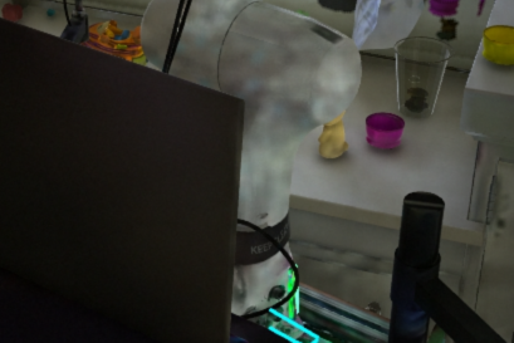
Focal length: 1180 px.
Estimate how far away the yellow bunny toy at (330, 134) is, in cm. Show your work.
True span ~ 3.7 cm
Edges: (319, 135), (344, 134)
Span in the image = sqrt((344 - 319)**2 + (135 - 134)**2) = 25 px
Distance = focal length * true span / span in the image = 1180 * 3.7 / 25 = 174.6 cm
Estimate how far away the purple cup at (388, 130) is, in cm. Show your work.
True span ~ 5.4 cm
Edges: (365, 128), (401, 132)
Span in the image = sqrt((401 - 365)**2 + (132 - 128)**2) = 36 px
Distance = focal length * true span / span in the image = 1180 * 5.4 / 36 = 177.0 cm
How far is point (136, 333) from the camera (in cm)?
103.4
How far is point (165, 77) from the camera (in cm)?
93.0
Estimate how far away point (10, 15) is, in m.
2.107
